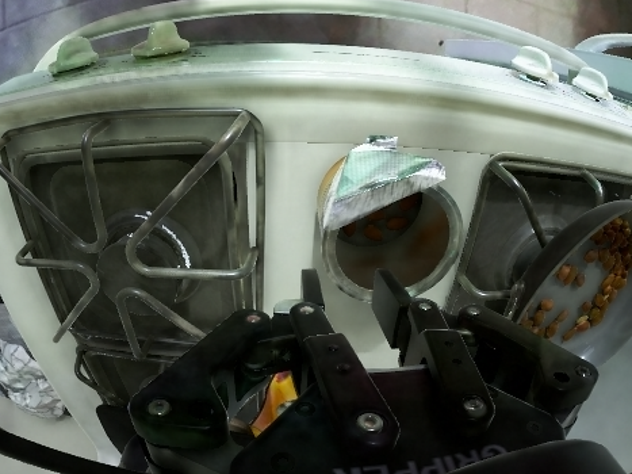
vertical error from the tool axis to the grate at [259, 136], wrist view ... 0.069 m up
vertical error from the tool axis to the curved rail at [221, 10], wrist view ... 0.197 m up
vertical error from the tool axis to the burner knob at [81, 52], wrist view ... 0.156 m up
vertical error from the tool axis to the spot at [98, 371], wrist view ... 0.193 m down
